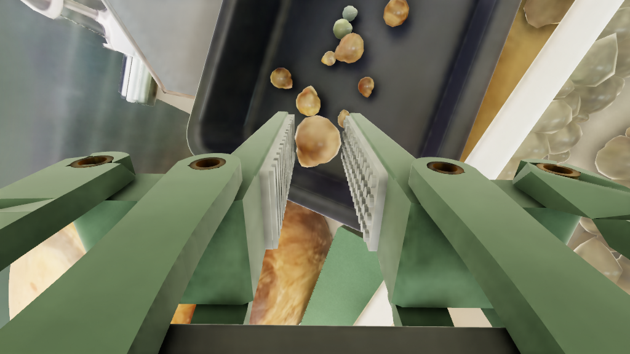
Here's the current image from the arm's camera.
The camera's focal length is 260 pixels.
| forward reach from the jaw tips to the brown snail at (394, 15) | 14 centimeters |
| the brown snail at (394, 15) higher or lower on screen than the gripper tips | higher |
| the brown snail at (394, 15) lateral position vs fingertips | right 7 centimeters |
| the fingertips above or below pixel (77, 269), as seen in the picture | above |
